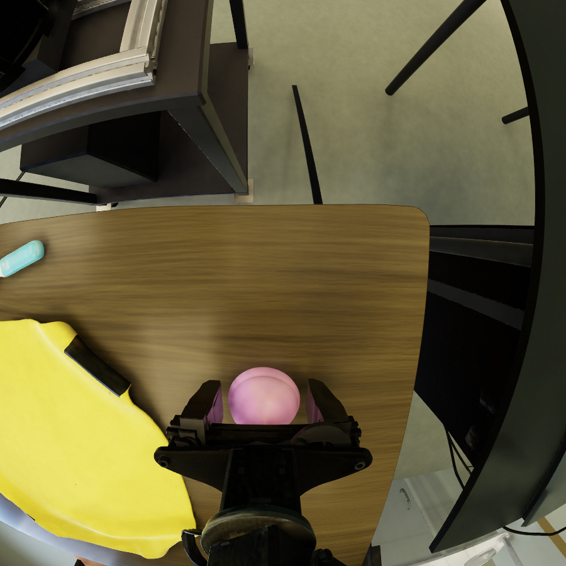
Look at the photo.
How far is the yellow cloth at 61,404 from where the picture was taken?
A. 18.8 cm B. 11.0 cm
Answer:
A
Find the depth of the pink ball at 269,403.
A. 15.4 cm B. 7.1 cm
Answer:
A
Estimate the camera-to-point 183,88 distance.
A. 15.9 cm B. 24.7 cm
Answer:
A
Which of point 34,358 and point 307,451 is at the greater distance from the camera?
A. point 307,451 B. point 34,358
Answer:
B
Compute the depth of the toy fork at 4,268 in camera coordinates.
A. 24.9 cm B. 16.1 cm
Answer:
B
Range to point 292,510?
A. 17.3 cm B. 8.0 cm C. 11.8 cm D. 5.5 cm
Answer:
B
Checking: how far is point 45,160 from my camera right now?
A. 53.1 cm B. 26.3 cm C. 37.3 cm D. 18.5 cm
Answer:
C
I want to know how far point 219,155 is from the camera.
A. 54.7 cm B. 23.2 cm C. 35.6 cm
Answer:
C
